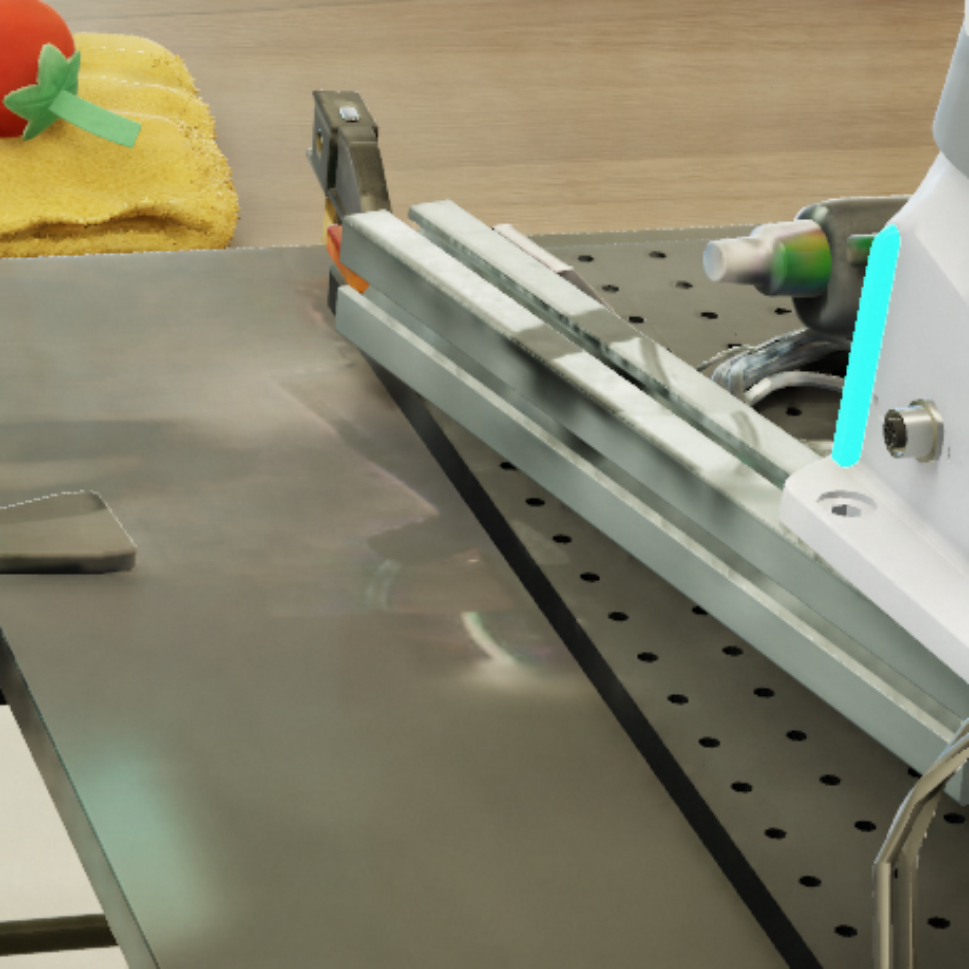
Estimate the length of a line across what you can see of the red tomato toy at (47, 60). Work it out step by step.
Physical size ≈ 4.6 cm
Endpoints: (43, 130), (51, 6)
Size in the image = √((51 - 43)² + (130 - 6)²) = 124 px
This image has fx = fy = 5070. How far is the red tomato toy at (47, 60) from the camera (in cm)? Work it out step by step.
Depth = focal length × physical size / size in the image = 5070 × 4.6 / 124 = 188.1 cm
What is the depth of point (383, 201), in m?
1.65
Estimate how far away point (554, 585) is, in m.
1.45
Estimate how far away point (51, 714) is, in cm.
138.4
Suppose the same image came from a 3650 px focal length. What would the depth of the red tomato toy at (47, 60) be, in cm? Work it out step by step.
Depth = focal length × physical size / size in the image = 3650 × 4.6 / 124 = 135.4 cm
